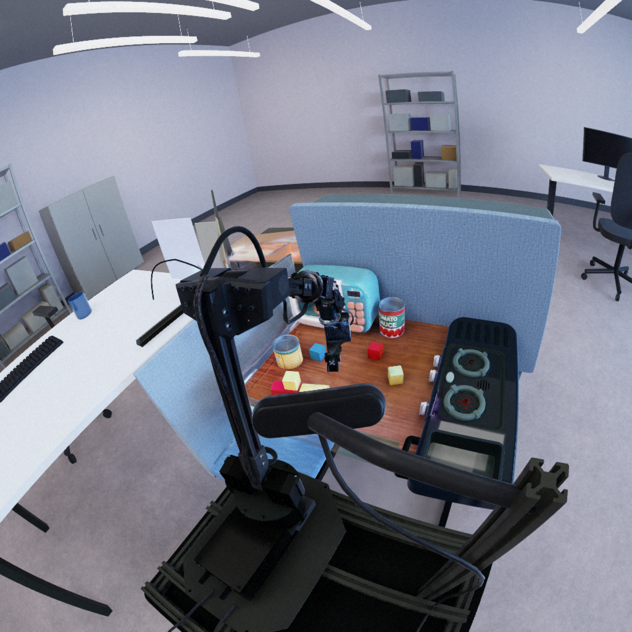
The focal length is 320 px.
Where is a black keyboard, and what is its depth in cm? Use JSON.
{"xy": [42, 355], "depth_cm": 91.4}
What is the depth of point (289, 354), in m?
0.747
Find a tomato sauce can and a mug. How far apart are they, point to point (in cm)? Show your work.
Tomato sauce can: pixel (387, 307), depth ≈ 80.1 cm
Mug: pixel (79, 303), depth ≈ 109.3 cm
Gap across the image ≈ 115.8 cm
Depth gap = 109.3 - 80.1 = 29.2 cm
Distance = sqrt(gap across the image^2 + depth gap^2) = sqrt(115.8^2 + 29.2^2) = 119.4 cm
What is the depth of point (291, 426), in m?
0.203
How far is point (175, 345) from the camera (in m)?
0.764
